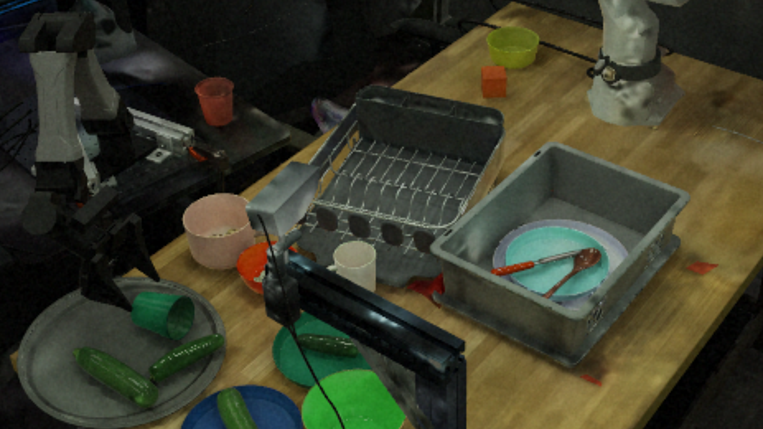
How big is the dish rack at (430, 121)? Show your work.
True span ≈ 29.6 cm
Opposite edges: (356, 110), (499, 139)
Span in the image = √((499 − 356)² + (139 − 110)²) = 146 px
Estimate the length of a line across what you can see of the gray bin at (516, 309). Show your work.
True span ≈ 30.7 cm
Opposite edges: (494, 189), (629, 305)
Span in the image = √((629 − 494)² + (305 − 189)²) = 178 px
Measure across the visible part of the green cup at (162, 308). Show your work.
True span ≈ 6.5 cm
Opposite edges: (159, 332), (165, 293)
Span in the image = √((165 − 159)² + (332 − 293)²) = 39 px
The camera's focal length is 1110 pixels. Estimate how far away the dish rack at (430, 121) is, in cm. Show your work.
Depth = focal length × true span / span in the image = 1110 × 29.6 / 146 = 225.0 cm
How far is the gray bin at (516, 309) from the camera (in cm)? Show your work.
Depth = focal length × true span / span in the image = 1110 × 30.7 / 178 = 191.4 cm
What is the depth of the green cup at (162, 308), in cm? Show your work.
Depth = focal length × true span / span in the image = 1110 × 6.5 / 39 = 185.0 cm
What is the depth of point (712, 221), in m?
2.083
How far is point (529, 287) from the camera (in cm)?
193.3
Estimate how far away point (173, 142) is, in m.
2.195
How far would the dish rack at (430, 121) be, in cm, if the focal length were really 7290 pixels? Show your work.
Depth = focal length × true span / span in the image = 7290 × 29.6 / 146 = 1478.0 cm
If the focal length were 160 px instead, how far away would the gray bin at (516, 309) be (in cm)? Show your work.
Depth = focal length × true span / span in the image = 160 × 30.7 / 178 = 27.6 cm
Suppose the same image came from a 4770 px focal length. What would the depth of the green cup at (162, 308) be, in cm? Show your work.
Depth = focal length × true span / span in the image = 4770 × 6.5 / 39 = 795.0 cm
